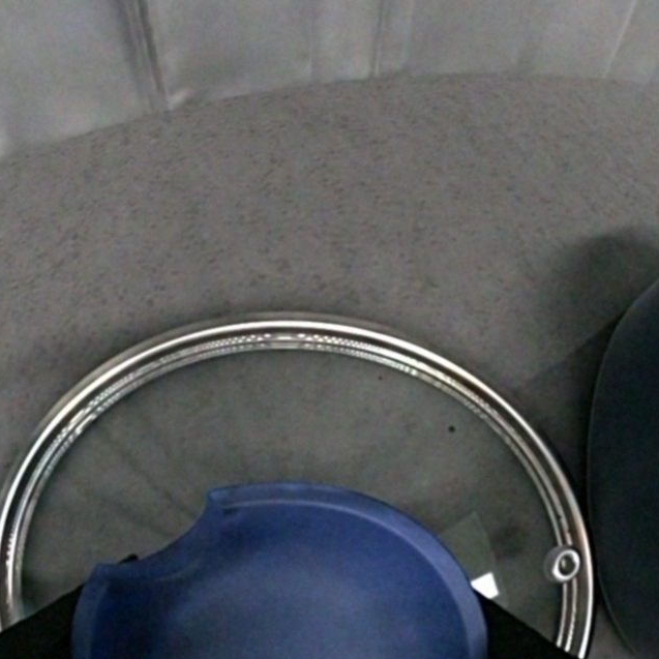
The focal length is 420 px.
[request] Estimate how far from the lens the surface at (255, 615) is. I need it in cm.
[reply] 5.7 centimeters
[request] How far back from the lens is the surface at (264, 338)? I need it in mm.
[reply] 122 millimeters
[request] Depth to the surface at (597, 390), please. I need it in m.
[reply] 0.117 meters
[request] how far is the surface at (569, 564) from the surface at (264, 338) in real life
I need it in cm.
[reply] 10.3 centimeters
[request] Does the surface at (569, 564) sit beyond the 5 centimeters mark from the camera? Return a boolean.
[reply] true
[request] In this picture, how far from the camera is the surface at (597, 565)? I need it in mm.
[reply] 94 millimeters
